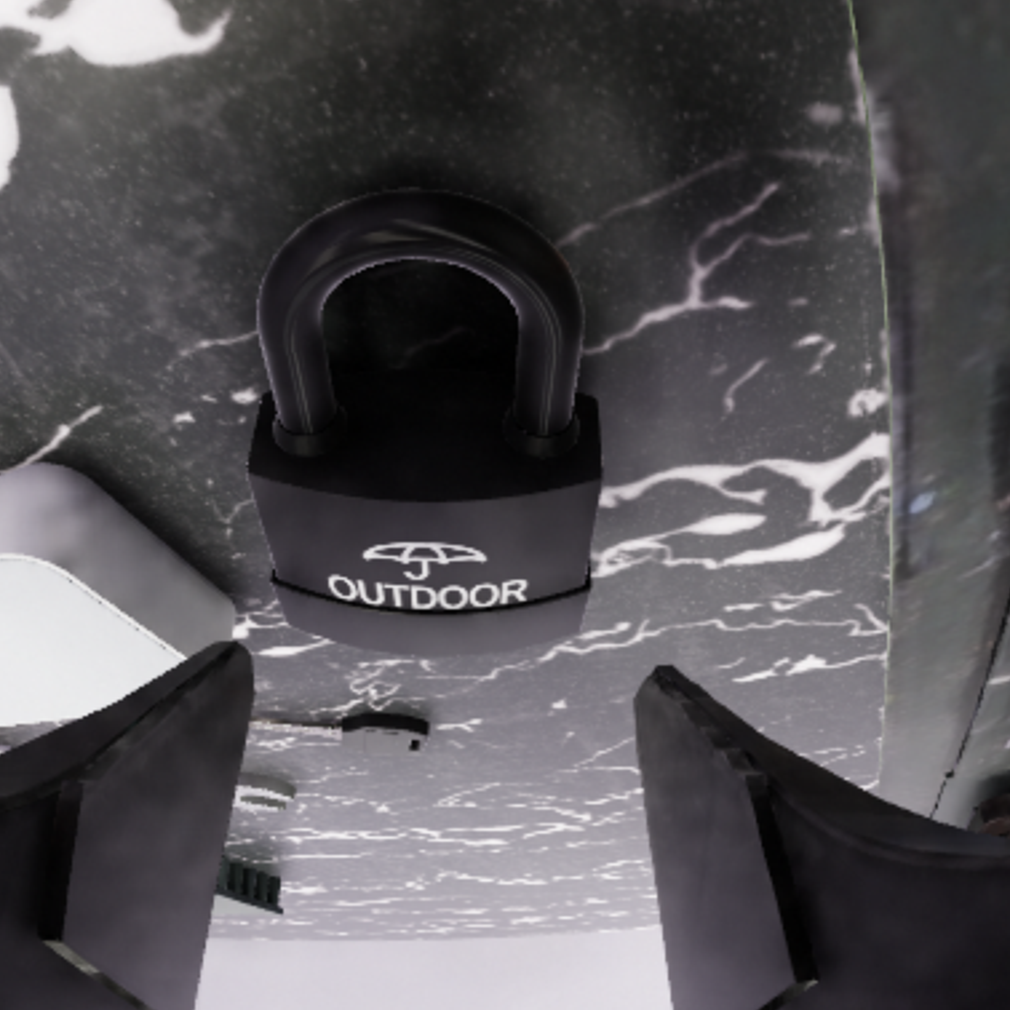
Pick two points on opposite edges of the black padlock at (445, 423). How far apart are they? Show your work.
Physical size ≈ 5.2 cm
Edge pixels: (256, 423), (601, 423)
Size in the image = 601 − 256 = 345 px
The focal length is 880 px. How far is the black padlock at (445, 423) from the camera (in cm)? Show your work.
Distance from the camera = focal length × physical size ÷ size in the image = 880 × 5.2 ÷ 345 = 13.3 cm
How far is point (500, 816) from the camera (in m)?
0.372
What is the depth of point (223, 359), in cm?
13.4
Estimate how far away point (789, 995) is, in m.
0.083
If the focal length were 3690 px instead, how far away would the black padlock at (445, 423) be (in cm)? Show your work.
Distance from the camera = focal length × physical size ÷ size in the image = 3690 × 5.2 ÷ 345 = 55.6 cm
